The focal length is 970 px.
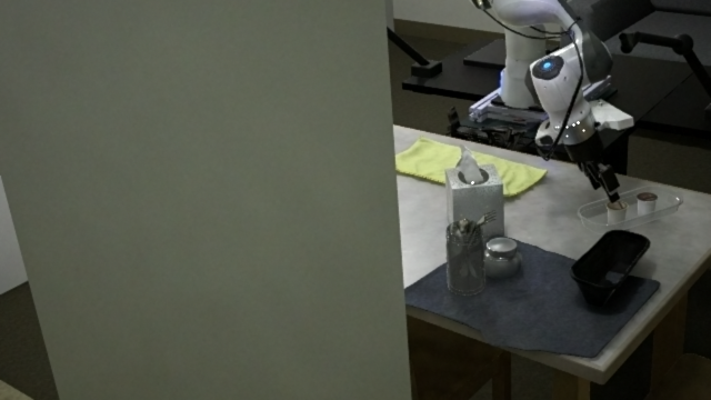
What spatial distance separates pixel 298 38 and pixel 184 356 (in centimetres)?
89.2

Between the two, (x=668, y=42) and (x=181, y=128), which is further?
(x=668, y=42)

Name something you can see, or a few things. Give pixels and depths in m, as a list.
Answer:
- black tray (617, 252): 2.017 m
- silver jar lid (502, 251): 1.973 m
- white wipe (470, 172): 2.121 m
- clear glass jar (459, 273): 1.931 m

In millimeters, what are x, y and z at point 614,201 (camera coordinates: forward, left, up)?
(2114, -564, -4)

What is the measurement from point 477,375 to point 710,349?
1.07 m

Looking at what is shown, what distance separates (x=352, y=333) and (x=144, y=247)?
567mm

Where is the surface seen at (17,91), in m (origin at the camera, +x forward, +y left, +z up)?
(2.141, 0.744, 0.238)

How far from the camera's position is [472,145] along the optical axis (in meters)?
2.65

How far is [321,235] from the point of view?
167.5 centimetres

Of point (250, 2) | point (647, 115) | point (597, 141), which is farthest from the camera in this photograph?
point (647, 115)

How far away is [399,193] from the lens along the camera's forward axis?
2412 mm

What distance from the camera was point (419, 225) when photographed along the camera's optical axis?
2.25 meters

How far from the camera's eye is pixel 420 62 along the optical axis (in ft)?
10.60

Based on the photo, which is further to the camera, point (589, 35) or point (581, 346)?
point (589, 35)

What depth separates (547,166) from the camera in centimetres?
249.0

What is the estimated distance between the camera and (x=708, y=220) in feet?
7.10

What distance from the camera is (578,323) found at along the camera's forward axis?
1832 mm

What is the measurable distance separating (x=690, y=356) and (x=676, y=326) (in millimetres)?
91
